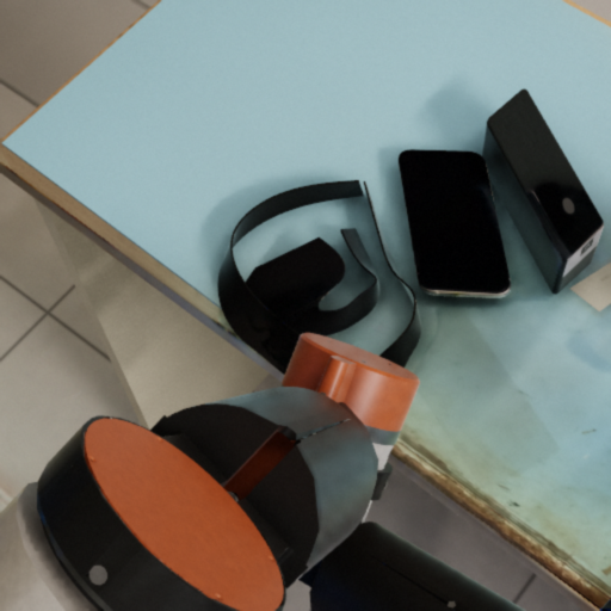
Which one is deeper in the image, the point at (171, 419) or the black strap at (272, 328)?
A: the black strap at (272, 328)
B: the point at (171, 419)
A
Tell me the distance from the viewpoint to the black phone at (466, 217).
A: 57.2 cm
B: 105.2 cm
B
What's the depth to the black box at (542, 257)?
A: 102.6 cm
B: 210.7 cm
A
